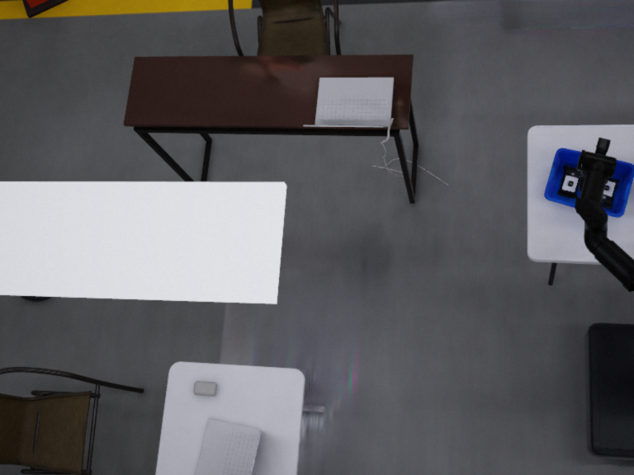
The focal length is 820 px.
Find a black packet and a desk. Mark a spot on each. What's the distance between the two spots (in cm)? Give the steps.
Black packet: at (566, 183), depth ~ 339.8 cm
Desk: at (164, 92), depth ~ 367.3 cm
Difference in the image plane ~ 176.9 cm
Depth difference = 367.3 - 339.8 = 27.5 cm
Distance = sqrt(difference in the image plane**2 + depth difference**2) = sqrt(176.9**2 + 27.5**2) = 179.0 cm
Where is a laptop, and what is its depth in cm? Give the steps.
Position in the image: (376, 103)
Edges: (317, 101), (391, 102)
Apparent span = sqrt((391 - 317)**2 + (102 - 101)**2) = 74 px
Physical span ~ 32.1 cm
Distance from the camera = focal length * physical span / apparent span = 820 * 32.1 / 74 = 355.7 cm
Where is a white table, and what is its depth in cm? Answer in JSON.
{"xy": [276, 392], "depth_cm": 342.1}
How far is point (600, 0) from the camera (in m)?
4.46
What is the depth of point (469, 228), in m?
4.23
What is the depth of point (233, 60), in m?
3.65
